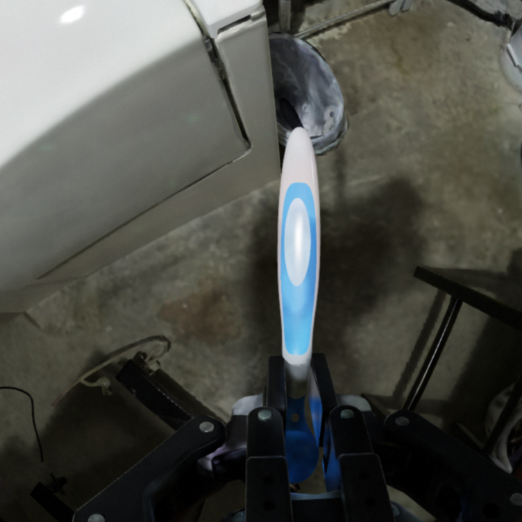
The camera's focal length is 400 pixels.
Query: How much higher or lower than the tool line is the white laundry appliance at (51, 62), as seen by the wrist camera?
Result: Target offset 16.6 centimetres up.
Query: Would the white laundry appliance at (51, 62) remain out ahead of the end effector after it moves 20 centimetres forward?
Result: No
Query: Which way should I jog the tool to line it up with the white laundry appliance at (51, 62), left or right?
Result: The answer is left.
